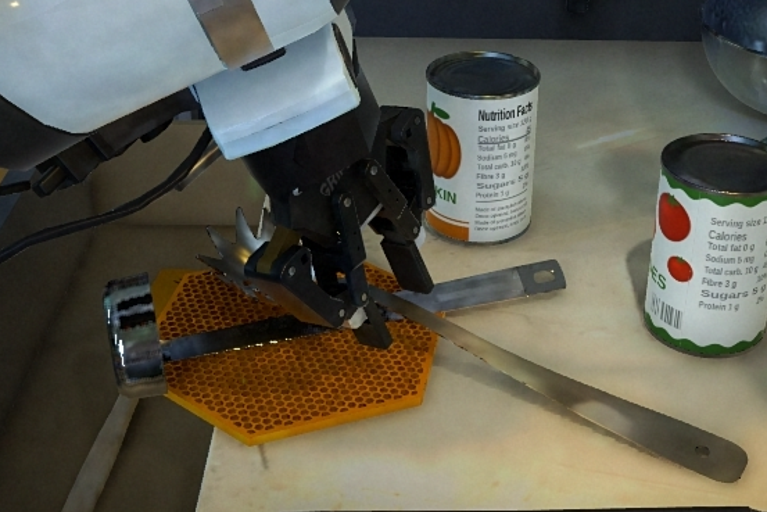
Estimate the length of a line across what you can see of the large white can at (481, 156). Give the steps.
Real size ≈ 13.4 cm
Edge pixels: (481, 245), (483, 51)
Apparent size = √((483 − 481)² + (245 − 51)²) = 194 px
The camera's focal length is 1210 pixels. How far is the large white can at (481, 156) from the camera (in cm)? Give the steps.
Distance = focal length × real size / apparent size = 1210 × 13.4 / 194 = 83.6 cm
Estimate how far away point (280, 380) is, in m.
0.683
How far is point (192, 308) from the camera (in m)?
0.739
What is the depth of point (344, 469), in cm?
62.6
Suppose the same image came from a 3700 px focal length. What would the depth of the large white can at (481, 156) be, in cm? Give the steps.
Distance = focal length × real size / apparent size = 3700 × 13.4 / 194 = 255.6 cm
